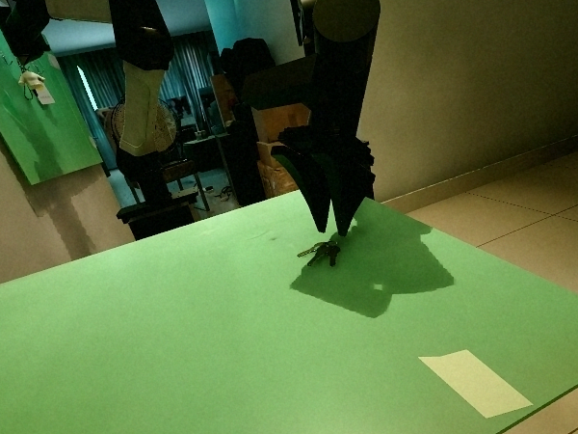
| further back: the keys near column 321, row 246 or point column 293, row 228 | point column 293, row 228 |
| point column 275, row 376 distance to camera (mm) | 222 |
| 3D distance between the keys near column 321, row 246 and point column 105, row 384 (mm) | 253 |
| point column 93, row 305 camera depth (mm) | 372 |
| nearer the camera, point column 105, row 384 or point column 488, row 414 | point column 488, row 414 |
| front-most of point column 370, row 405, point column 470, row 184 | point column 370, row 405 |
| d(point column 275, row 376, point column 293, row 228) (mm) | 252 |
